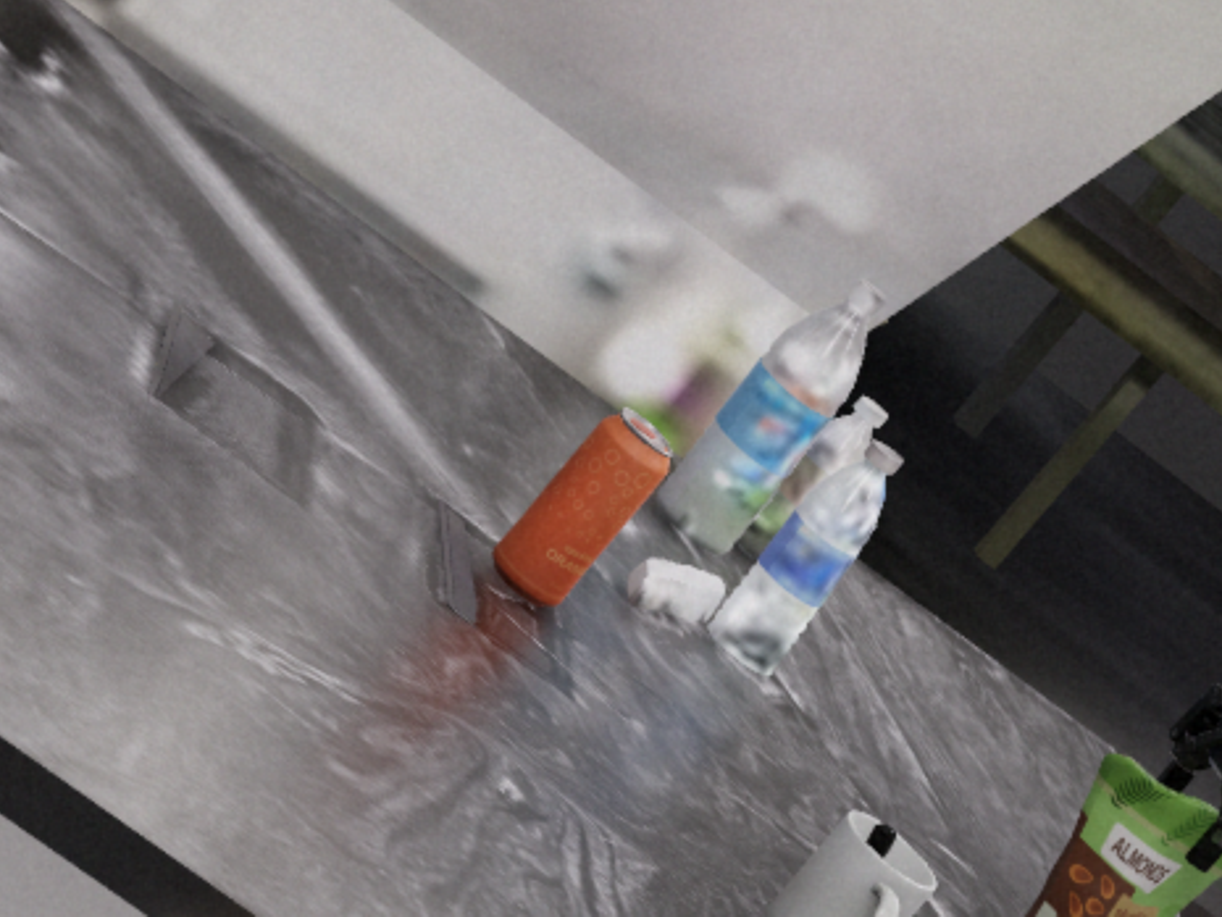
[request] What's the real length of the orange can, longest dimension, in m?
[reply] 0.16
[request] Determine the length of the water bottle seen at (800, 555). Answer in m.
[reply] 0.20
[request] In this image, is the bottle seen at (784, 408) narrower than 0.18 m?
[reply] Yep
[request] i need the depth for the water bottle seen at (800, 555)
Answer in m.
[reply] 3.75
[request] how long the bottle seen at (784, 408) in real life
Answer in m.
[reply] 0.25
